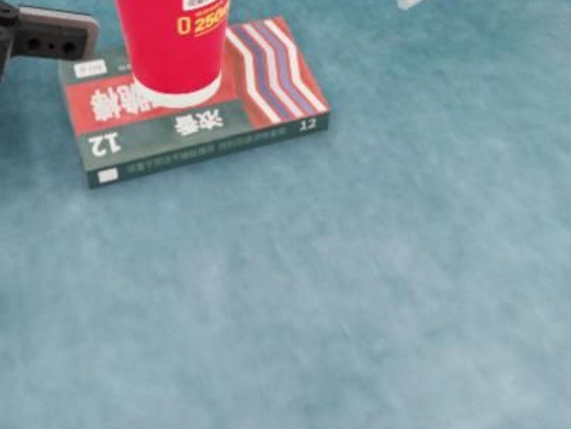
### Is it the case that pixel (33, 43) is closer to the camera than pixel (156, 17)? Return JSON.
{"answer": true}

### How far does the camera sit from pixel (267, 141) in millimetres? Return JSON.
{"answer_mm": 477}

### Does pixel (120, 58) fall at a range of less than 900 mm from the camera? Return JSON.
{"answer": true}

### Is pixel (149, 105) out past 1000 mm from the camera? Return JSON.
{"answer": false}

